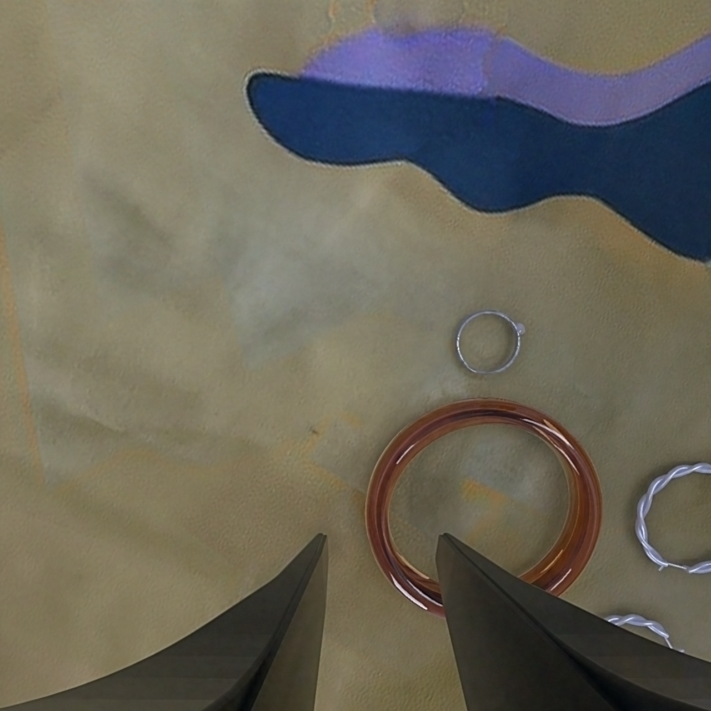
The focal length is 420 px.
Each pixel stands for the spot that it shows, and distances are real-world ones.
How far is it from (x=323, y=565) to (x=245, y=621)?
0.04 metres

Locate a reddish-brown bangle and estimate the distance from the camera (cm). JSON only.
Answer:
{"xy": [441, 422], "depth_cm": 12.6}

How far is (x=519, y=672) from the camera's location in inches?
2.47

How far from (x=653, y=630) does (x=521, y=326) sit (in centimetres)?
11.7

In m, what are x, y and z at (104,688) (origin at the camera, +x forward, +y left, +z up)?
(0.039, 0.023, -0.031)

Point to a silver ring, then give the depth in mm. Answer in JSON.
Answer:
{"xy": [516, 327], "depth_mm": 133}

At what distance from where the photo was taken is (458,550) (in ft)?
0.32

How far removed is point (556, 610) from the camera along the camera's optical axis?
63 mm

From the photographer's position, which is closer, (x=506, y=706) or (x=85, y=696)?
(x=85, y=696)

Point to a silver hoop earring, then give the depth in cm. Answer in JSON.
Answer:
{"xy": [701, 566], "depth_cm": 14.2}

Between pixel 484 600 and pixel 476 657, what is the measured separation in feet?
0.05

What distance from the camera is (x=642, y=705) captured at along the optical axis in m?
0.04

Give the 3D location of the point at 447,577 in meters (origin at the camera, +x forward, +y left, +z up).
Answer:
(0.103, -0.023, -0.054)

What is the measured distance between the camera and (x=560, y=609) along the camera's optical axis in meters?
0.06

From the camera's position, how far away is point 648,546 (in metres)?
0.14

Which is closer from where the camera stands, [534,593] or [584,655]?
[584,655]

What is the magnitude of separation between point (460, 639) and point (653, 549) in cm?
9.1

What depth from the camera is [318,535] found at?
0.361ft

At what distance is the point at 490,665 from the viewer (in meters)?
0.07

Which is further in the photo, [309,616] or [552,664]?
[309,616]
